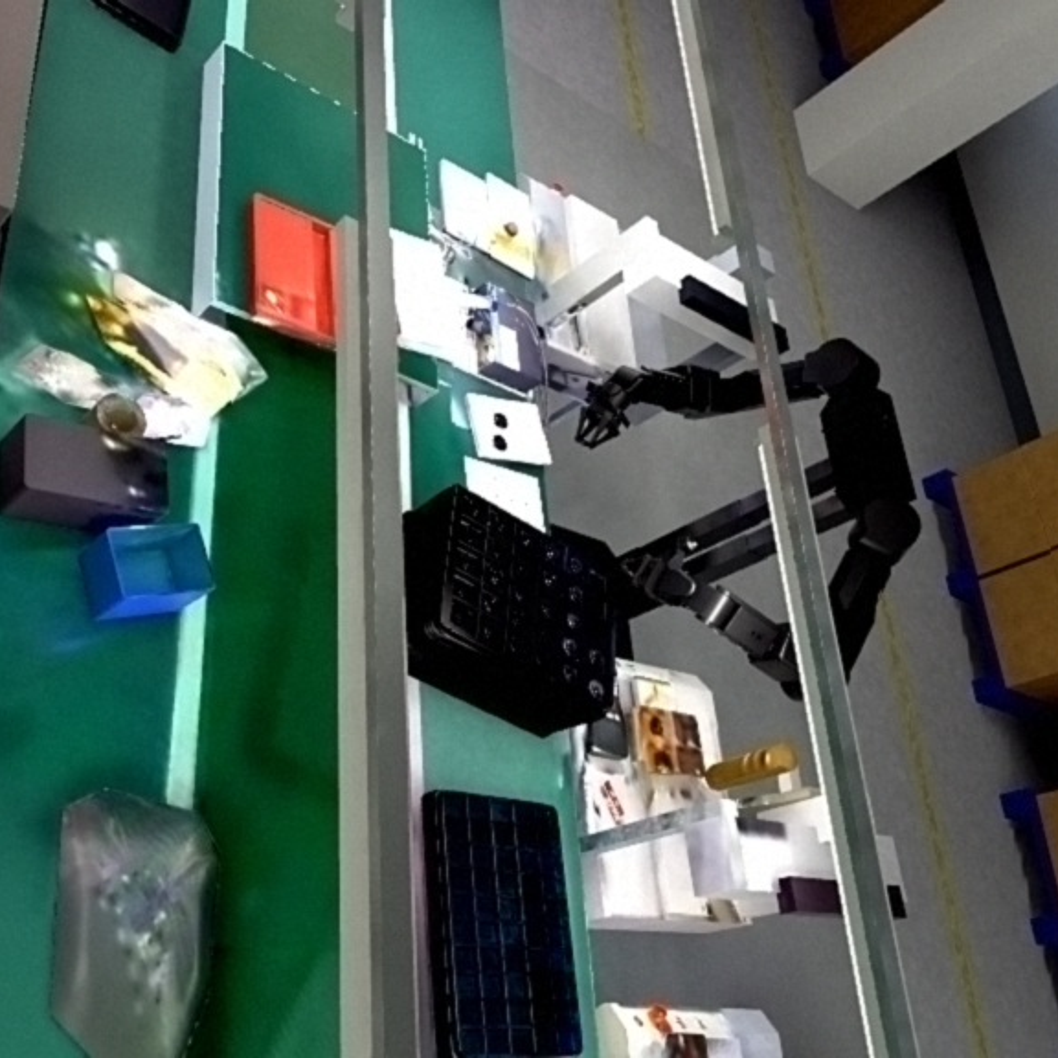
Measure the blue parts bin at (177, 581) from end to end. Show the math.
True span ≈ 21.2 cm
Opposite edges: (82, 576), (209, 561)
Span in the image = √((209 - 82)² + (576 - 561)²) = 128 px
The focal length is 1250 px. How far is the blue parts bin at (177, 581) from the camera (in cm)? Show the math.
Depth = focal length · true span / span in the image = 1250 · 21.2 / 128 = 207.0 cm
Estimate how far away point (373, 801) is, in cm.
131.4
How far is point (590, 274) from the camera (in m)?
3.147
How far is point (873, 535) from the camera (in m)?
2.550
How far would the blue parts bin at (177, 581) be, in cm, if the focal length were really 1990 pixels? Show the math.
Depth = focal length · true span / span in the image = 1990 · 21.2 / 128 = 329.6 cm
